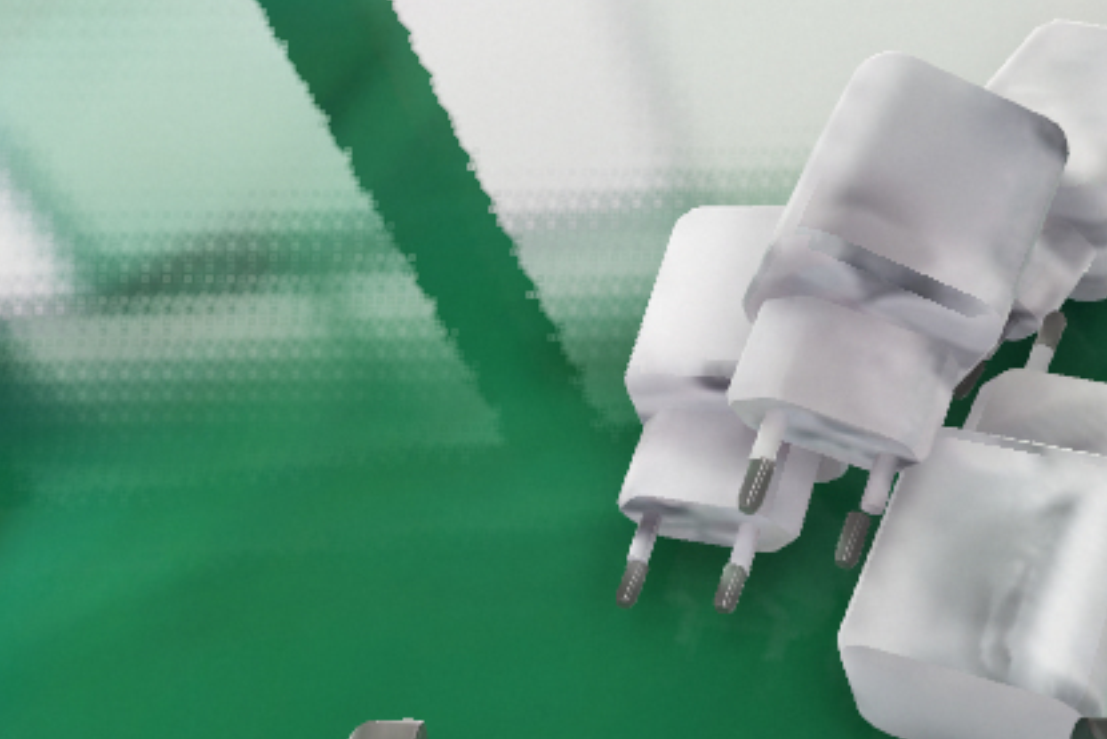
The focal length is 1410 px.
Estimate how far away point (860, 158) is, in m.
0.22
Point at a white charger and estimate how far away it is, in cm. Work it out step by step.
Position in the image: (964, 209)
Endpoints: (808, 449), (981, 86)
Size in the image = sqrt((981 - 808)^2 + (449 - 86)^2) = 402 px
Actual size ≈ 6.6 cm
Distance from the camera = focal length * actual size / size in the image = 1410 * 6.6 / 402 = 23.1 cm
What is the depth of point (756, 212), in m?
0.27
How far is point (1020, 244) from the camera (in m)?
0.22
